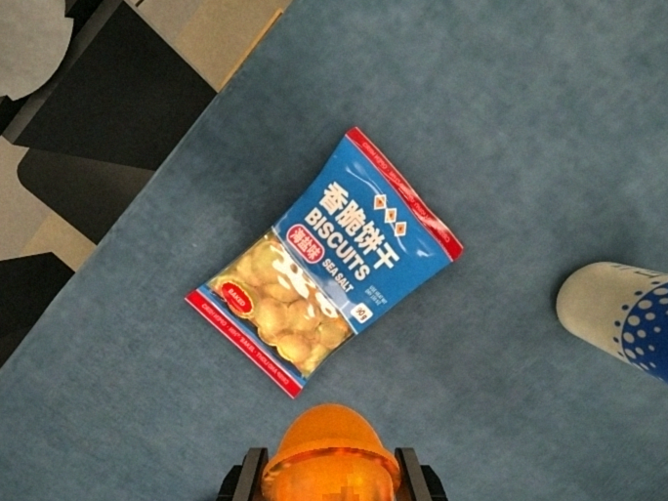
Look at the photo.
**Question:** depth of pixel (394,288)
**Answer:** about 19.4 cm

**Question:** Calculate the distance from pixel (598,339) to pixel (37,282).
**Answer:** about 81.2 cm

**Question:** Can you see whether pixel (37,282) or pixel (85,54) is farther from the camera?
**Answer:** pixel (37,282)

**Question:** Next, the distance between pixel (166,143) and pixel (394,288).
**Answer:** about 34.5 cm

